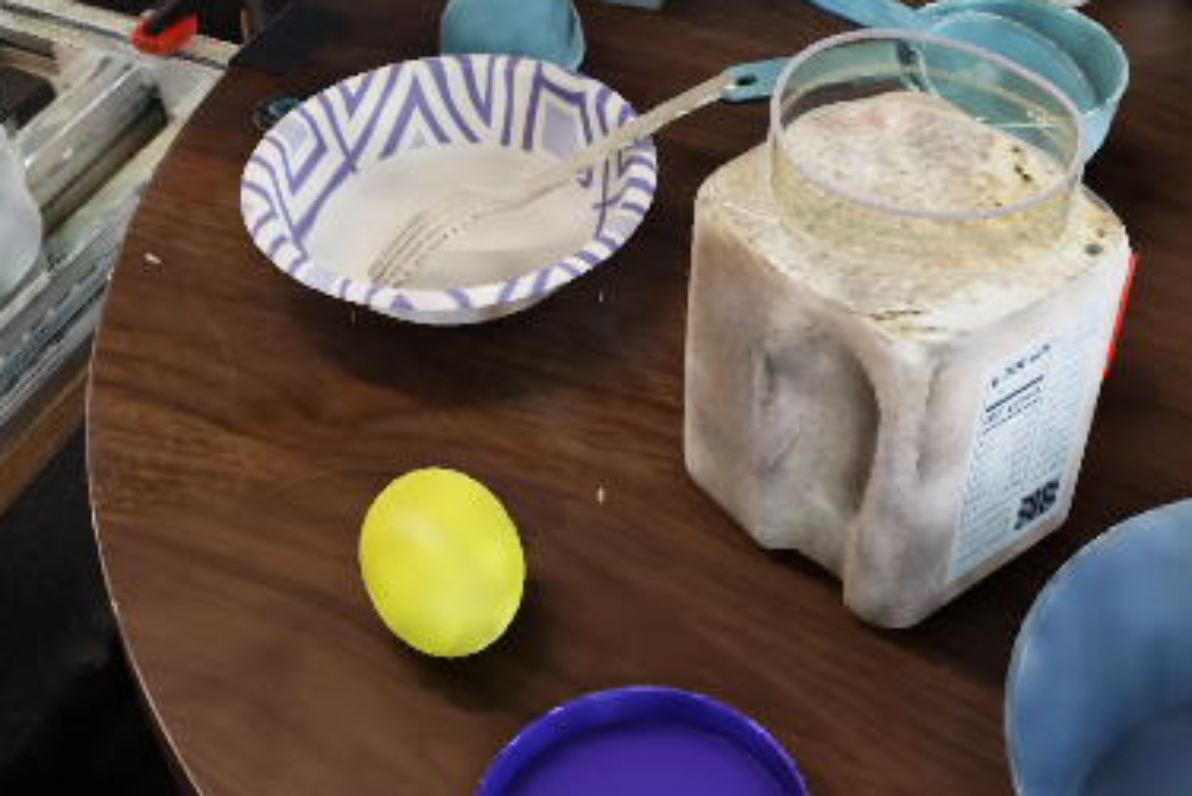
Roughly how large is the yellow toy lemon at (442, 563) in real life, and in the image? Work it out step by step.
True size ≈ 5.3 cm
Edges: (442, 470), (442, 655)
Size in pixels = 655 - 470 = 185 px
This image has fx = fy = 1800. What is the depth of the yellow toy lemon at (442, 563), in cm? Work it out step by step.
Distance = focal length * true size / size in pixels = 1800 * 5.3 / 185 = 51.6 cm
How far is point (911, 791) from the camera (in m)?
0.50
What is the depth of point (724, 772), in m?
0.50
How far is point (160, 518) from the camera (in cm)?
56.5
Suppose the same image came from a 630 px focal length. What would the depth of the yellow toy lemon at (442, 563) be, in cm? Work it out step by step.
Distance = focal length * true size / size in pixels = 630 * 5.3 / 185 = 18.0 cm
